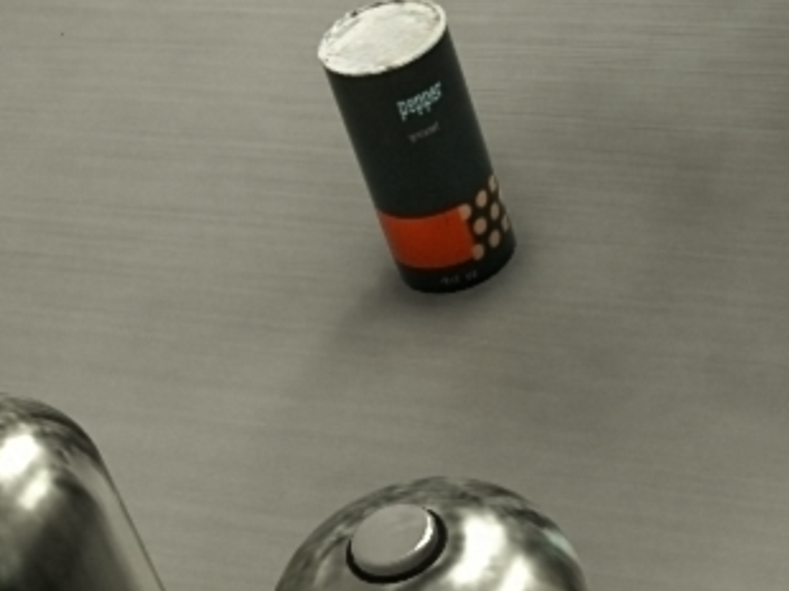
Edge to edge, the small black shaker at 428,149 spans 0.040 m.
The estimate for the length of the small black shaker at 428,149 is 0.095 m.
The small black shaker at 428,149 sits 0.732 m from the camera.
